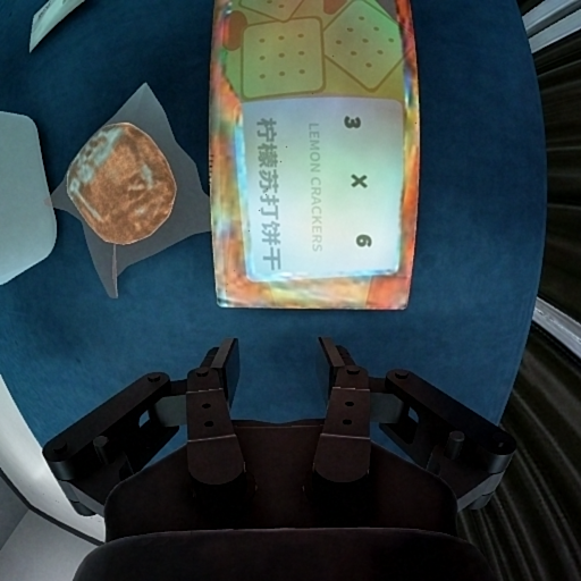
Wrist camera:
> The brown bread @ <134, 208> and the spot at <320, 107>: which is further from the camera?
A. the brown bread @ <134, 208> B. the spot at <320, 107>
A
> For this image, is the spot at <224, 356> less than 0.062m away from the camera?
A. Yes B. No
B
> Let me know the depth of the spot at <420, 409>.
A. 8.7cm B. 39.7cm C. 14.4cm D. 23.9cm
A
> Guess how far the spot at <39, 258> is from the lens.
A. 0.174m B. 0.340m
A
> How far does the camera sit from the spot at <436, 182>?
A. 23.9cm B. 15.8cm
B
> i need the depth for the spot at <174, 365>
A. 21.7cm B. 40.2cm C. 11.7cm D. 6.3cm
A
